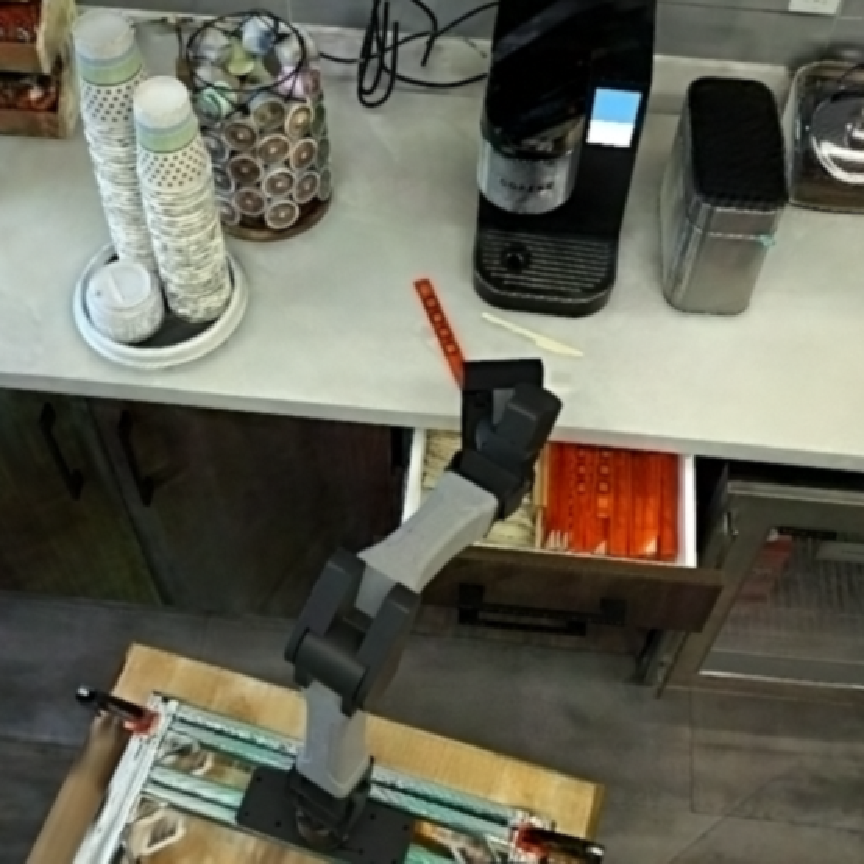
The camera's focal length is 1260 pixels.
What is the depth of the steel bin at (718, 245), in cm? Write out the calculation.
True span ≈ 32.4 cm
Edges: (695, 313), (753, 79)
Span in the image = sqrt((753 - 695)^2 + (313 - 79)^2) = 241 px
Distance from the camera = focal length * true span / span in the image = 1260 * 32.4 / 241 = 169.4 cm
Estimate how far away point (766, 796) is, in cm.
222.8
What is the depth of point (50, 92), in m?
1.868
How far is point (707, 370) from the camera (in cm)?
169.4
